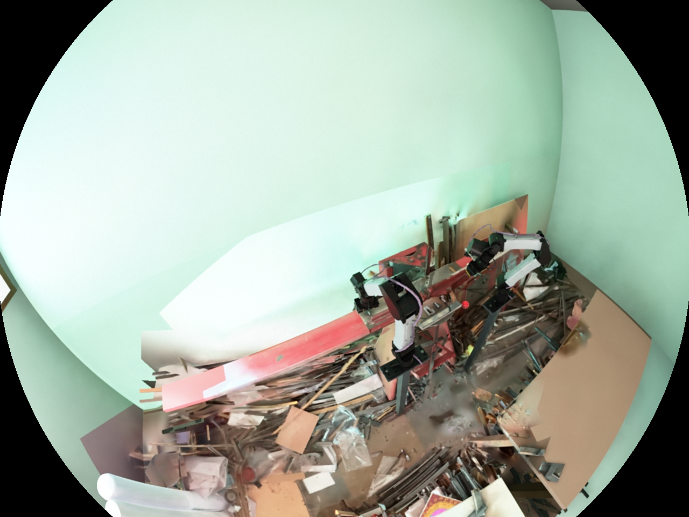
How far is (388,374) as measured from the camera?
0.899 m

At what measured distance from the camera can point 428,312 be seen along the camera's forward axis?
110.1cm

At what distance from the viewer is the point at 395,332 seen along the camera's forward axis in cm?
81.1

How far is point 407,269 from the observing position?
44.89 inches

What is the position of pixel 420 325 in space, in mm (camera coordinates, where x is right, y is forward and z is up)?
(354, 1052, -314)

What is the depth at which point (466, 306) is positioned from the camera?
116.9cm

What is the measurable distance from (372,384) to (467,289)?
3.470 ft

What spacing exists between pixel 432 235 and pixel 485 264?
0.610m

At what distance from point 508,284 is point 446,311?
1.118 ft

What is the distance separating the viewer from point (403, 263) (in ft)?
3.714

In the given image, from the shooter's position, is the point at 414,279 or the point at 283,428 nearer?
the point at 414,279

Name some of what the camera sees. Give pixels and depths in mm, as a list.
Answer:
- white strip [358,389]: 1562 mm
- brown cardboard square [297,441]: 1285 mm
- clear plastic bag [356,447]: 1297 mm

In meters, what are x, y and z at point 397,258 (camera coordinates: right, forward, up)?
(0.262, 1.164, 0.001)

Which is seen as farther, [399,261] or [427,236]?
[427,236]

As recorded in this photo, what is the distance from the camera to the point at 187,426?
4.391 feet

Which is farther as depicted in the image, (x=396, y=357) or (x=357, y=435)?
(x=357, y=435)

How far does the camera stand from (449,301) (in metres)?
1.124

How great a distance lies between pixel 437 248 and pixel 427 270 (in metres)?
0.442
